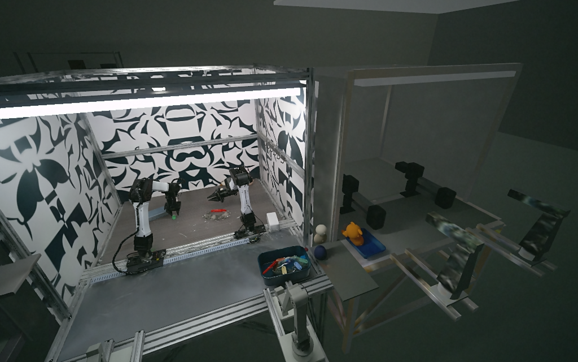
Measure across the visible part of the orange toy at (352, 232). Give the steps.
Actual size ~ 15.4 cm
Opposite edges: (343, 224), (363, 241)
Apparent size = sqrt((363 - 343)**2 + (241 - 224)**2) = 26 px
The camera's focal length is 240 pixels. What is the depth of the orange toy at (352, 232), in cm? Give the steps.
Distance = focal length * actual size / apparent size = 240 * 15.4 / 26 = 142.2 cm
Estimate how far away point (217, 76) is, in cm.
87.7
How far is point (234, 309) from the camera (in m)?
1.10
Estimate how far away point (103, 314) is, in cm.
108.7
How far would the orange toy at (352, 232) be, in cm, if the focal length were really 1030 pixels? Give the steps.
Distance = focal length * actual size / apparent size = 1030 * 15.4 / 26 = 610.1 cm
